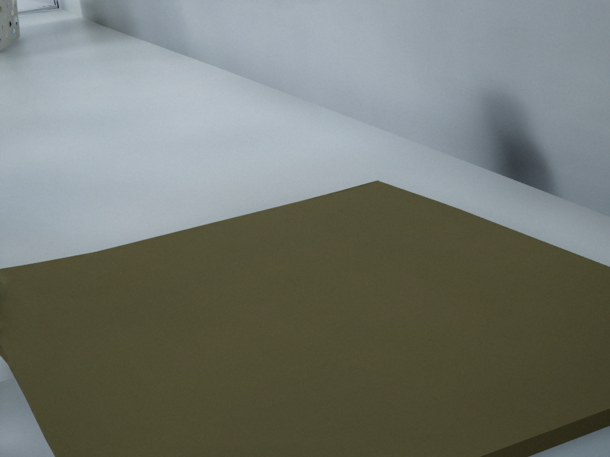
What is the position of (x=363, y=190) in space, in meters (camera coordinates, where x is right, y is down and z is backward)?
(0.030, -0.019, -0.520)

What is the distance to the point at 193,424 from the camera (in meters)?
0.332

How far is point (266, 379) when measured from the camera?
35.4cm

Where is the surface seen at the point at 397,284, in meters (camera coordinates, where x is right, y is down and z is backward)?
(0.038, 0.023, -0.415)

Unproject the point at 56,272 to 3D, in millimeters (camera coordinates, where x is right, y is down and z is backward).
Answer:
(-109, 19, -449)

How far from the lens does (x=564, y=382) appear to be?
13.31 inches

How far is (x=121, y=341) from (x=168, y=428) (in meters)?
0.066

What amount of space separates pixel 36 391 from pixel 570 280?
0.209 m

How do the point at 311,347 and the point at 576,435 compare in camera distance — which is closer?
the point at 576,435

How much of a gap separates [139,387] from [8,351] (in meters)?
0.064

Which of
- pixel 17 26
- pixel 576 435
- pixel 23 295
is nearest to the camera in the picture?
pixel 576 435

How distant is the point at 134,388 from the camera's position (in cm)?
35.5

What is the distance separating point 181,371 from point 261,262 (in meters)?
0.093

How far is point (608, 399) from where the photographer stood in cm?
32.7

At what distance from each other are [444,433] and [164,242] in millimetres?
197

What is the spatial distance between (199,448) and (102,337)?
89 millimetres

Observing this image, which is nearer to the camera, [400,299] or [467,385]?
[467,385]

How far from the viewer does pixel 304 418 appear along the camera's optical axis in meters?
0.331

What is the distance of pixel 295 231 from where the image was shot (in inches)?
18.70

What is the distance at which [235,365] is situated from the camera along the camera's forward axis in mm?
365

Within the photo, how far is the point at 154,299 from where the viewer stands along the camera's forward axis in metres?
0.417

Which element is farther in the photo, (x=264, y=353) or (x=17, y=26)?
(x=17, y=26)

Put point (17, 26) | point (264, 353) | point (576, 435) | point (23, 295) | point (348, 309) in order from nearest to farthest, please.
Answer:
1. point (576, 435)
2. point (264, 353)
3. point (348, 309)
4. point (23, 295)
5. point (17, 26)
